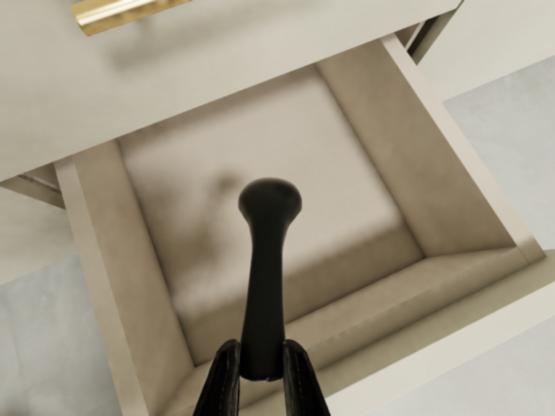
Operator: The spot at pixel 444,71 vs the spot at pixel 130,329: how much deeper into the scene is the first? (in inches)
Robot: Roughly 5.8 inches.
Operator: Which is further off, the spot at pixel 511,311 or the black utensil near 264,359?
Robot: The spot at pixel 511,311.
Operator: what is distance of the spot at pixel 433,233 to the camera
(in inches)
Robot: Roughly 13.9 inches.
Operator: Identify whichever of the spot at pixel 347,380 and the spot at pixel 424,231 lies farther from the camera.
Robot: The spot at pixel 424,231.
